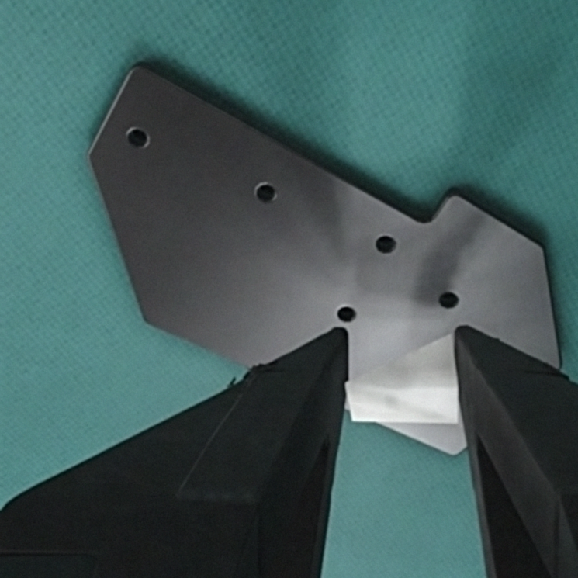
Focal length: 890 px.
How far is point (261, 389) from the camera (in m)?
0.120
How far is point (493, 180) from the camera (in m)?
0.165
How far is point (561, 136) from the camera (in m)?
0.160
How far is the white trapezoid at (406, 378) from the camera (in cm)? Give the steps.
Real size ≈ 1.8 cm
Edges: (353, 378), (456, 378)
Size in the image = 456 - 353 = 103 px
Depth = focal length * real size / size in the image = 890 * 1.8 / 103 = 15.6 cm
